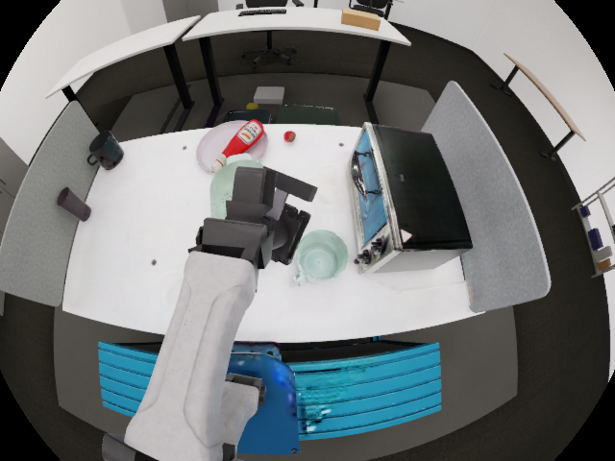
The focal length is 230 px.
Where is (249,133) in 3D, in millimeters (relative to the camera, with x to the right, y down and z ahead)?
(-193, -321, 711)

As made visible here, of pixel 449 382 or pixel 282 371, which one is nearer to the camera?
pixel 282 371

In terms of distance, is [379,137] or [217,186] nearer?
[379,137]

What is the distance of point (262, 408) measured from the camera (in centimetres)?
39.5

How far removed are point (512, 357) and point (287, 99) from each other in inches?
107.20

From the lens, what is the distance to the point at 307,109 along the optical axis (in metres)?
1.510

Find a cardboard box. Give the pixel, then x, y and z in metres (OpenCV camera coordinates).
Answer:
(355, 14), at (0.315, -1.429, 1.048)

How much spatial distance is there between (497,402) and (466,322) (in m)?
0.732

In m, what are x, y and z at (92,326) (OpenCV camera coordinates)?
(-1.364, 0.607, 0.936)

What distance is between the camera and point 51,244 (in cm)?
46.3

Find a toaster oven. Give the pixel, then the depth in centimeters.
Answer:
(394, 211), 47.5 centimeters

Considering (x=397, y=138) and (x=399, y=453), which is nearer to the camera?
(x=397, y=138)

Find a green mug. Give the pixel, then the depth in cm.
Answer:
(316, 254), 63.8 cm

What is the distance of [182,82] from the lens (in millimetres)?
1402

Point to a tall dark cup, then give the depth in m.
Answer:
(77, 204), 0.549 m

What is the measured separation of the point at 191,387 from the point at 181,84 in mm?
2030

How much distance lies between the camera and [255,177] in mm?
266

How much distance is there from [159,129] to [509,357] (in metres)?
3.281

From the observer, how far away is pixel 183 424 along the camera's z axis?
9.7 cm

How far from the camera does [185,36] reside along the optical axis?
0.986 meters

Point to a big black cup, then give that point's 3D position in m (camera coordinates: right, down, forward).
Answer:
(110,158), at (-0.803, -0.293, 0.680)

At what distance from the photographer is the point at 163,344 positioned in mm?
136
